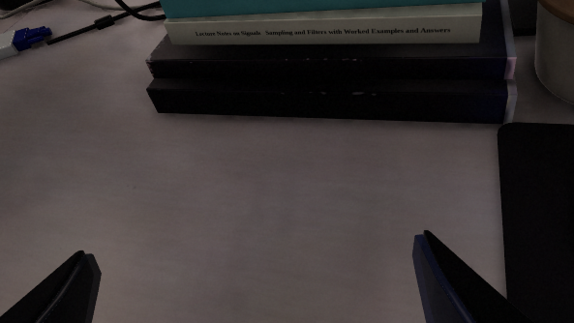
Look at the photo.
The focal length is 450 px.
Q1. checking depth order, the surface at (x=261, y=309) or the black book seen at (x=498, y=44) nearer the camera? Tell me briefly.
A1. The surface at (x=261, y=309) is closer to the camera.

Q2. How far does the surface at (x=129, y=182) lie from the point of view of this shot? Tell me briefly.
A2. Maybe 358 mm.

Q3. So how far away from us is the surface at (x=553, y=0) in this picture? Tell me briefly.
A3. The camera is 283 mm from the surface at (x=553, y=0).

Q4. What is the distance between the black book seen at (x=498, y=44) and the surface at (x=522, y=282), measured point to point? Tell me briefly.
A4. ~164 mm

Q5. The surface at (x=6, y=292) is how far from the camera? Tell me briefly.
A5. It's about 308 mm away.

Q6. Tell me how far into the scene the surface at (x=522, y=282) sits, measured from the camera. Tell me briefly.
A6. Looks like 239 mm.

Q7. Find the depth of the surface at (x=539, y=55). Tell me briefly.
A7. Approximately 326 mm.

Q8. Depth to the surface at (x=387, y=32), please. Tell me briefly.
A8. It's roughly 326 mm from the lens.

